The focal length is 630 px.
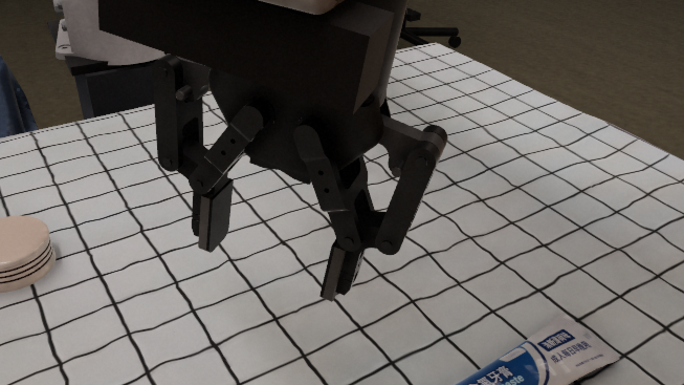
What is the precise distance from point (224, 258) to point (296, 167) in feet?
0.787

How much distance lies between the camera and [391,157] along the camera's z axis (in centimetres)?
27.7

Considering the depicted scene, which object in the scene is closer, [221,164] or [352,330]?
[221,164]

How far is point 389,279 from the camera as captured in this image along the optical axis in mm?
494

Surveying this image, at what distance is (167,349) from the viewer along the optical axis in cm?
42.5

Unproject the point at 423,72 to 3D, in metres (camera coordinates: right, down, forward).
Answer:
(0.109, -0.159, 0.843)

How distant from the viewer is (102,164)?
24.59 inches

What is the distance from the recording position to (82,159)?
0.629 metres

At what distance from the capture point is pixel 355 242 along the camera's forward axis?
298 millimetres

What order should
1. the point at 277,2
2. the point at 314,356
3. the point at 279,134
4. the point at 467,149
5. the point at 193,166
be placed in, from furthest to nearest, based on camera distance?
the point at 467,149
the point at 314,356
the point at 193,166
the point at 279,134
the point at 277,2

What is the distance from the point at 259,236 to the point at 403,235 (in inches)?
10.59

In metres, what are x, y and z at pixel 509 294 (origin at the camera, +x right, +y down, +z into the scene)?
(0.128, 0.077, 0.486)

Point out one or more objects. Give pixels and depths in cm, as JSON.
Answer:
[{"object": "toothpaste tube", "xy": [557, 348], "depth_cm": 41.9}]

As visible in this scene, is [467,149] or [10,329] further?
[467,149]

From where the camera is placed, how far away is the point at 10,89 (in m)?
0.824

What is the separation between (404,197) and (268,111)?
70 millimetres

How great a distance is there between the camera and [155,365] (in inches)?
16.22

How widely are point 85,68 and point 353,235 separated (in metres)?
0.644
